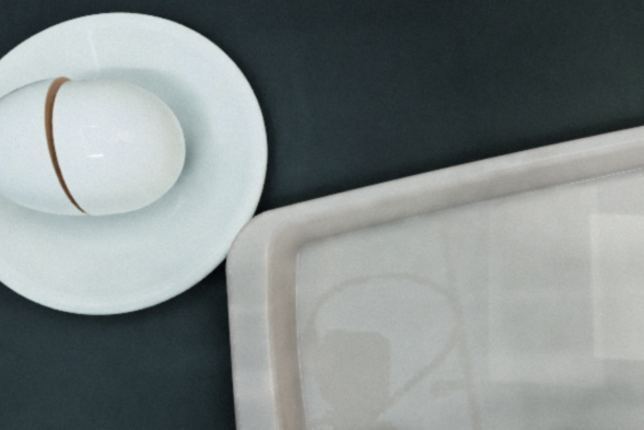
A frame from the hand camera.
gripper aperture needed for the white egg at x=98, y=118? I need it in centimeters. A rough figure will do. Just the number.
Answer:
3
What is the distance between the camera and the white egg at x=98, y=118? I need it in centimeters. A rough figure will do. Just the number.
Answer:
13
